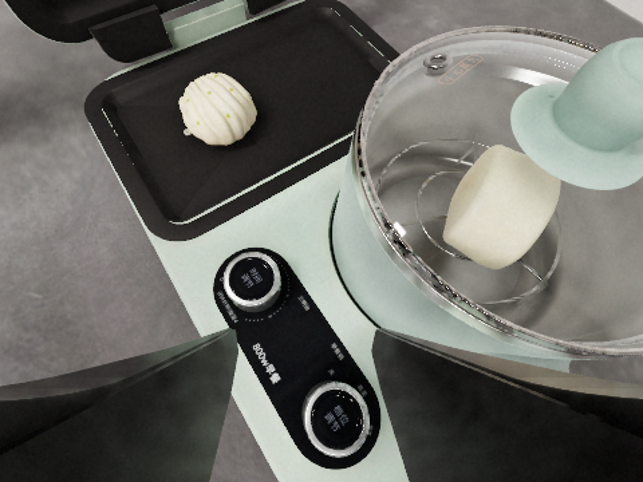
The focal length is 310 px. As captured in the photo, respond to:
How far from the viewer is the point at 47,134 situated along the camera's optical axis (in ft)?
0.927

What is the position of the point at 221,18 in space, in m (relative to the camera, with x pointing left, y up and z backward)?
(0.090, 0.198, -0.269)

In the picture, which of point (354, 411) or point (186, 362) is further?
point (354, 411)

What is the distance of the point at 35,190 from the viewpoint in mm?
259

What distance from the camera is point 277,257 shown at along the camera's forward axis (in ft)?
0.661

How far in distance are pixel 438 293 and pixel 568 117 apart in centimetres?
7.3

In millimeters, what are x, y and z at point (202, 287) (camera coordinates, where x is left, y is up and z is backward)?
(75, -29, -189)

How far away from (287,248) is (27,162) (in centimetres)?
27.4

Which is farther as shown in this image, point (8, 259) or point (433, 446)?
point (8, 259)

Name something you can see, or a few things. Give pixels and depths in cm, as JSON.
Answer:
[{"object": "cream twisted bun", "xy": [217, 102], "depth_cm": 21.3}, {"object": "clear pot lid", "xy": [548, 237], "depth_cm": 11.0}]

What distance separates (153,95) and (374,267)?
9.51 inches

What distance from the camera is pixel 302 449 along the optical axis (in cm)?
16.3

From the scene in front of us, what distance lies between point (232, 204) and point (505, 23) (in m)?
0.425

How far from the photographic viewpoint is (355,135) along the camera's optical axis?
13.7 centimetres

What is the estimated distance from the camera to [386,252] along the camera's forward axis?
12.4 centimetres

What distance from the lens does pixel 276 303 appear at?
19.0 centimetres

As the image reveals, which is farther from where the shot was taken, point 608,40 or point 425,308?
point 608,40

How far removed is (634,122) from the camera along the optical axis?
0.100 m
